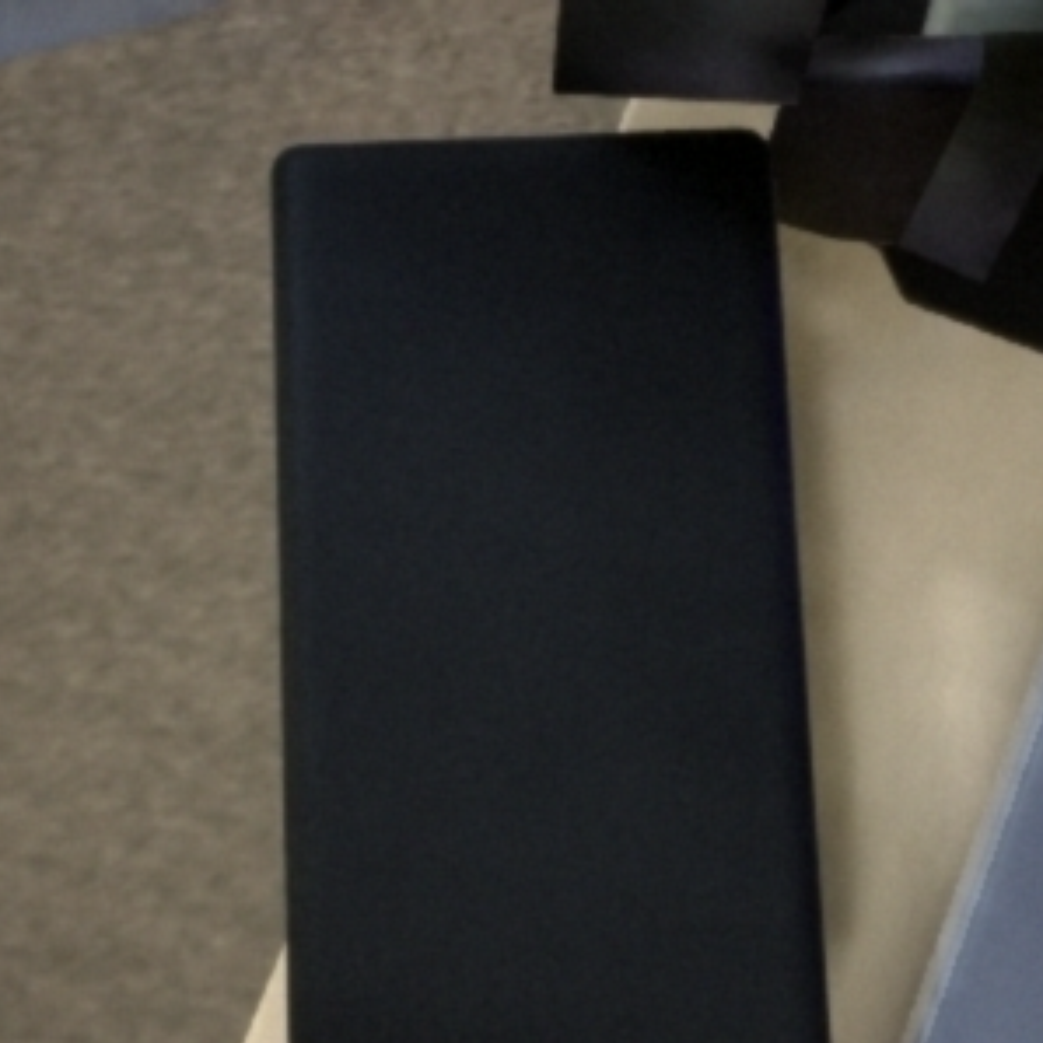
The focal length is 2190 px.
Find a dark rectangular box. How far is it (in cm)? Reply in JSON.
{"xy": [519, 397], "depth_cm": 31.4}
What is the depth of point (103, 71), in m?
1.156
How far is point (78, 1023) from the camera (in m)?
1.066
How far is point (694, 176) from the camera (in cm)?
32.1
